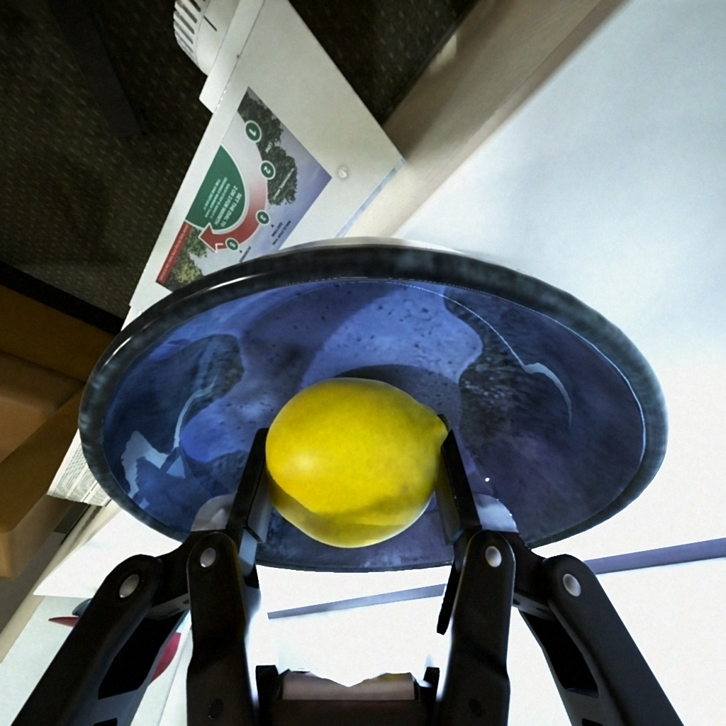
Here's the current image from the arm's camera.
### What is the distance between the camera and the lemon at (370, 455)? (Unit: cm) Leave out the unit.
8.5

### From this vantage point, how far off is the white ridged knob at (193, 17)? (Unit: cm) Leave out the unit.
17.6

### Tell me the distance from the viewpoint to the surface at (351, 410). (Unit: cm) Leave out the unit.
9.1

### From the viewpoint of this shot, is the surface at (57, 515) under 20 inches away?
No.

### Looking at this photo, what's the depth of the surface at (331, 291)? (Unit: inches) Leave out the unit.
3.7

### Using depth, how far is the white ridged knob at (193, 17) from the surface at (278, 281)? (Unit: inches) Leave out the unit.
10.7

